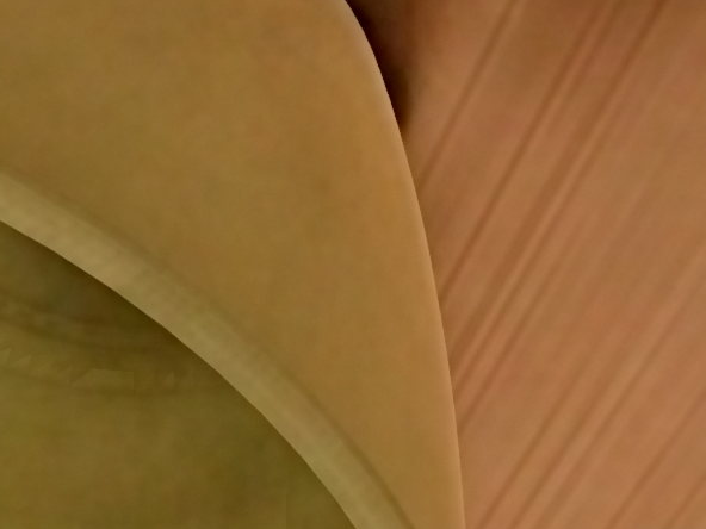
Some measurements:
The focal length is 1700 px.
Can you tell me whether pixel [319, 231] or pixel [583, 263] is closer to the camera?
pixel [319, 231]
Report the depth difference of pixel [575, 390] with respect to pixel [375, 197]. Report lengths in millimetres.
53
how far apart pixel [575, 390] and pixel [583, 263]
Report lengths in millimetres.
14
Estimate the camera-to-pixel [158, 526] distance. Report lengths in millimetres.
145
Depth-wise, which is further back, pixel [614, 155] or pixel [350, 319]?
pixel [614, 155]
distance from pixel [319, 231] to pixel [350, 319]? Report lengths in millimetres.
6
